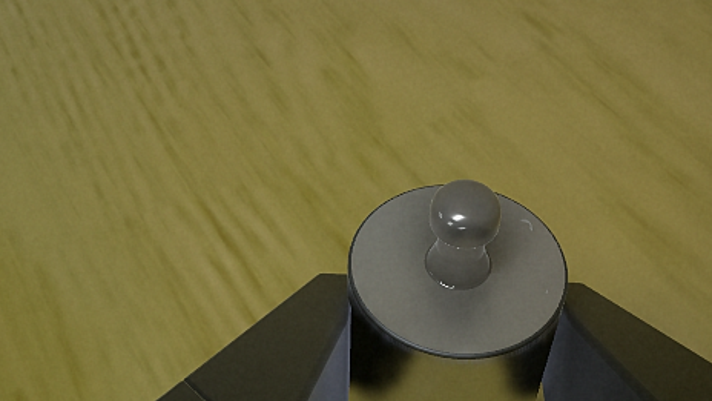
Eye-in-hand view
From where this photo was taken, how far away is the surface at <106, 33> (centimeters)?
Approximately 24.9 cm.

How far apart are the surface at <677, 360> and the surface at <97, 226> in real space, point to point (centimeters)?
16.2 cm or so.

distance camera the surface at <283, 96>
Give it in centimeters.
Somewhere near 21.6 cm.

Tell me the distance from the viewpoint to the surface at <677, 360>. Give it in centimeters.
That's 8.5 cm.

